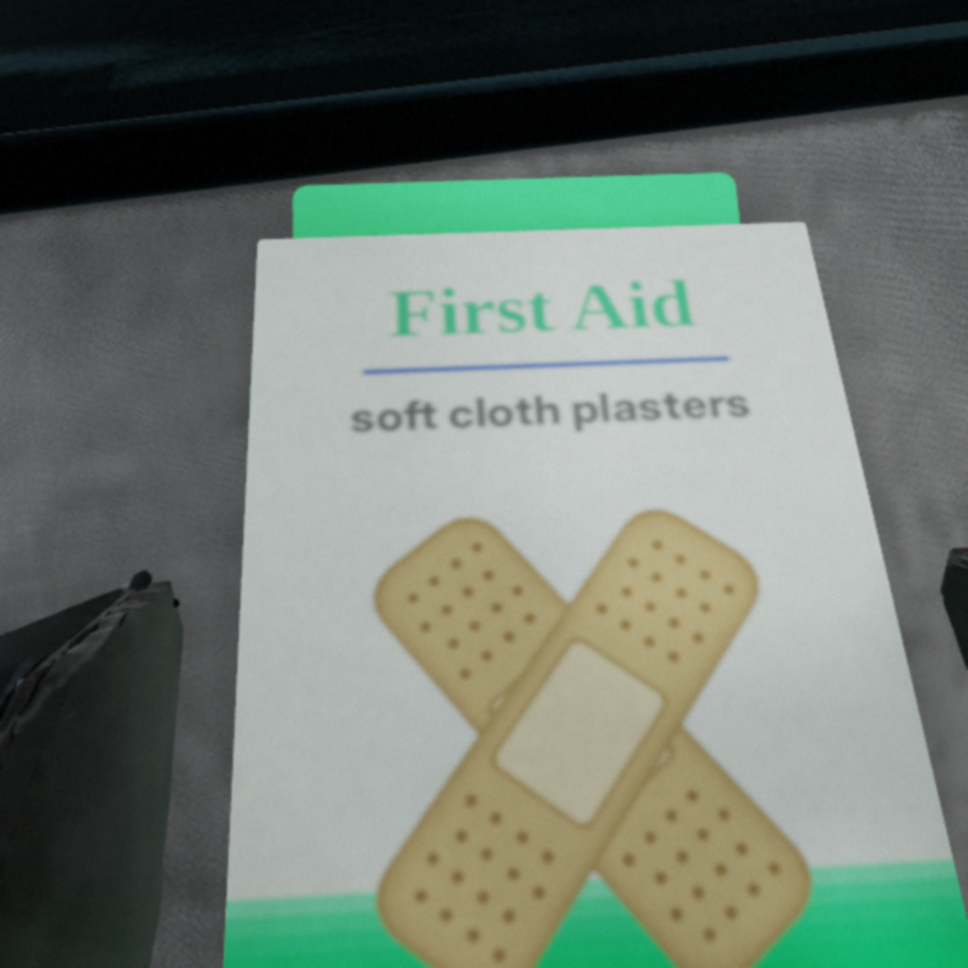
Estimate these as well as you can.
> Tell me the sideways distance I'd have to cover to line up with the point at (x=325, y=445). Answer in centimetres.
Probably 2.4 cm left.
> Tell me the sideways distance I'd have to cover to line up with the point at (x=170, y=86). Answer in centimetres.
Probably 5.2 cm left.
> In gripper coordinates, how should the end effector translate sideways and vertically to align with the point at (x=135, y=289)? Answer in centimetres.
The gripper should go 5.4 cm left and 1.5 cm up.
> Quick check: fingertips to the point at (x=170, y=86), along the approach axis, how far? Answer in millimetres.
The point at (x=170, y=86) is 82 mm ahead.
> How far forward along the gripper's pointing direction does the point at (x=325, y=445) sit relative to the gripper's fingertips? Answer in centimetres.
0.8 cm.
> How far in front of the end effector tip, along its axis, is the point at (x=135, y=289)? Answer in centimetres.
About 5.1 cm, forward only.
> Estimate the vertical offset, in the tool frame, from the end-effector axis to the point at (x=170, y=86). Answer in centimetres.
Move the gripper 3.7 cm up.
